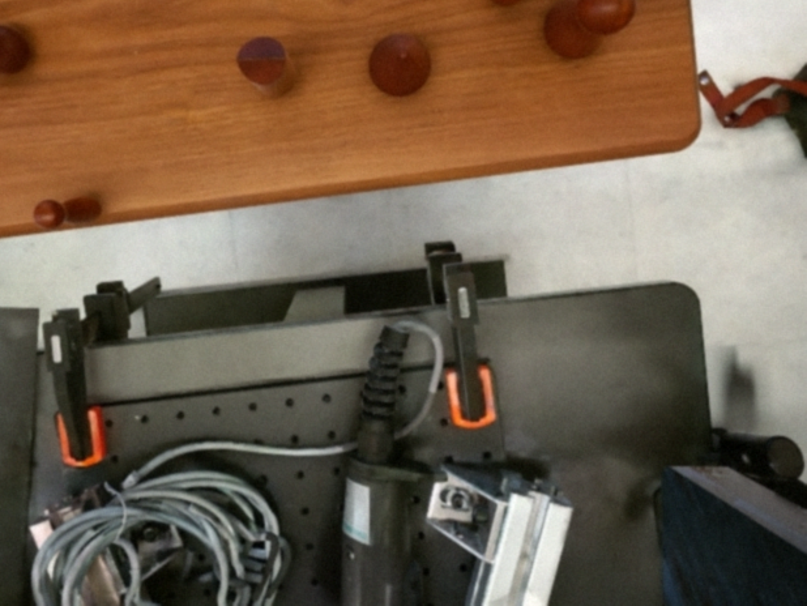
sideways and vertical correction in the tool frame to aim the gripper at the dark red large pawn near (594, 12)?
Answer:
15.5 cm to the right / 16.1 cm up
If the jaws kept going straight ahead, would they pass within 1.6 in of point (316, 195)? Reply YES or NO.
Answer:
NO
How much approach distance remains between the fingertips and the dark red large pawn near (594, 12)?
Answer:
28.7 cm
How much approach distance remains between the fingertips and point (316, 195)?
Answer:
38.3 cm
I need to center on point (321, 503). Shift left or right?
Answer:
right
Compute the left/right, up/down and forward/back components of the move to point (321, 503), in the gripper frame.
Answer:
1.0 cm to the right / 14.2 cm down / 39.7 cm forward
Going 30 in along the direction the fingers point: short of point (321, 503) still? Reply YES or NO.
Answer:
NO
